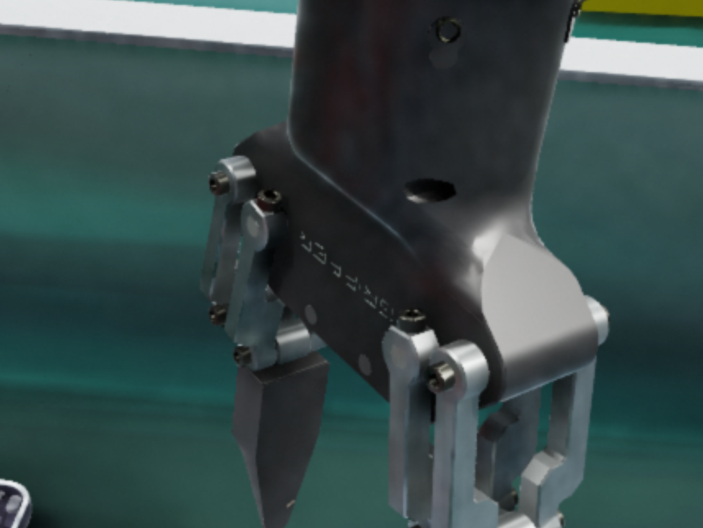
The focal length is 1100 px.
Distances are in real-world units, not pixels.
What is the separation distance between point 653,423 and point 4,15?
0.464 metres

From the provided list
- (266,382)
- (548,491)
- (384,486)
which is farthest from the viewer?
(384,486)

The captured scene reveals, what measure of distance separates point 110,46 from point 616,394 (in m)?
0.385

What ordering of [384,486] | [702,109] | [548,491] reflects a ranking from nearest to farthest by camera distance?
[548,491], [384,486], [702,109]

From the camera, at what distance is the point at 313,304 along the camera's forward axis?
0.241 metres

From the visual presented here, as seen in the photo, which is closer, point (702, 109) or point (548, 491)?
point (548, 491)

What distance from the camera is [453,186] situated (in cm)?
20.3

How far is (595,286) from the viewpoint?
50.1cm

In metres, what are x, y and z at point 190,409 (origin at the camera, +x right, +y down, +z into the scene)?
(-0.059, 0.053, 0.401)

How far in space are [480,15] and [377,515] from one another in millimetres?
225

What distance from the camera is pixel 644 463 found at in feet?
1.330

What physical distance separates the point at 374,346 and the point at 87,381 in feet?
0.692

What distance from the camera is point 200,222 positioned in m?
0.510

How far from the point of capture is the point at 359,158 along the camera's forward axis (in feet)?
0.643

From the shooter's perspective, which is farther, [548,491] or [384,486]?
[384,486]

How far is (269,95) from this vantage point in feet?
2.072

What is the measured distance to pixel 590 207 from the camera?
0.561 meters

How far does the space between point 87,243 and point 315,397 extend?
22.8 cm

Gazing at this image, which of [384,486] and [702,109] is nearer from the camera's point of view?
[384,486]

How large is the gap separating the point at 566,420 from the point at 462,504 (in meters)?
0.028

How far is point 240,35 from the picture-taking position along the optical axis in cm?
68.4

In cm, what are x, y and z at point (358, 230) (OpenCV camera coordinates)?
(0.1, -0.7, 22.0)

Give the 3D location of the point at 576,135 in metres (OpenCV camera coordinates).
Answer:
(0.124, -0.071, 0.629)
